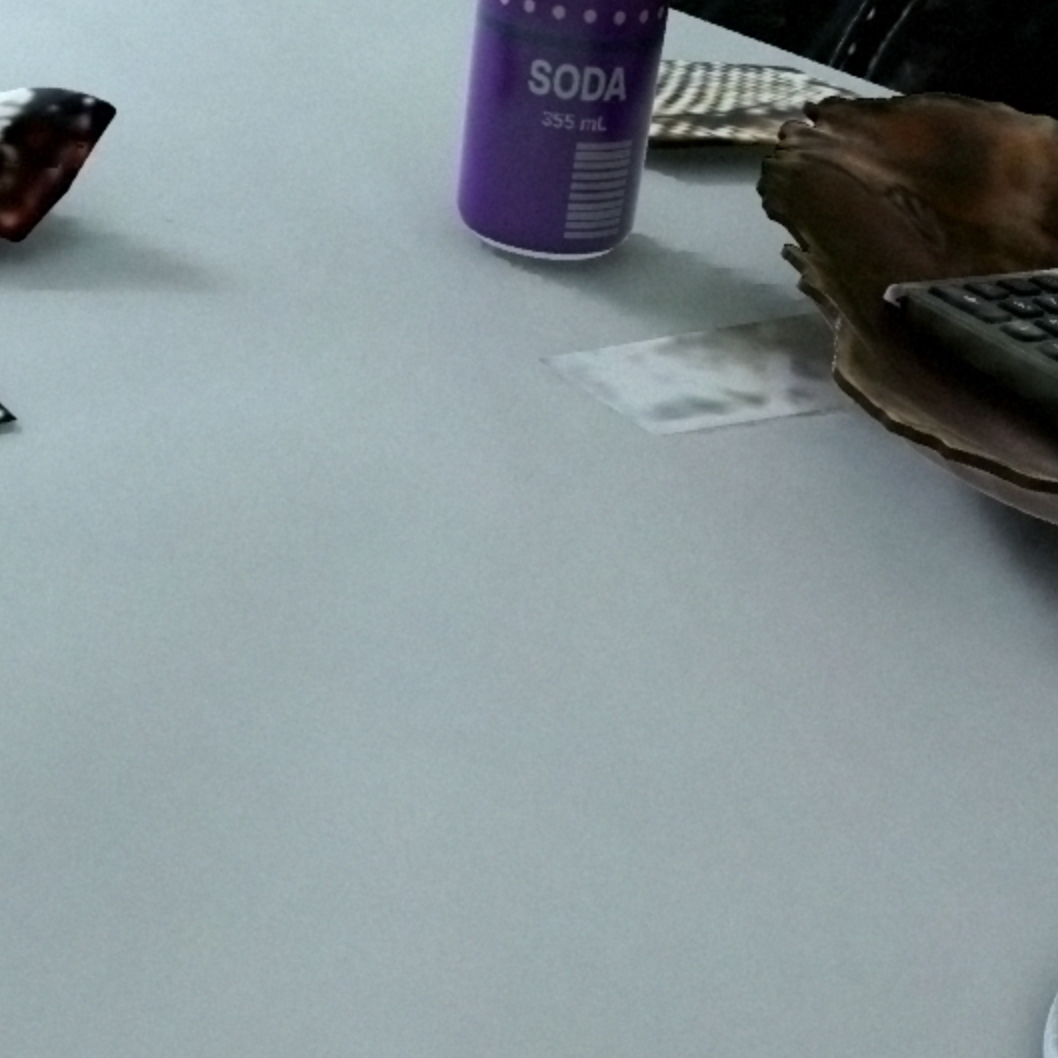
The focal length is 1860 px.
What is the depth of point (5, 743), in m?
0.392
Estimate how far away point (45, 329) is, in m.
0.563
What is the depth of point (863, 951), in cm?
37.2
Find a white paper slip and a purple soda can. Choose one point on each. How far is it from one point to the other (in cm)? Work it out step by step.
White paper slip: at (763, 363), depth: about 60.7 cm
Purple soda can: at (571, 171), depth: about 63.7 cm
Difference across the image: about 9.5 cm
Depth difference = 63.7 - 60.7 = 3.0 cm
Total distance = sqrt(difference across the image^2 + depth difference^2) = sqrt(9.5^2 + 3.0^2) = 10.0 cm
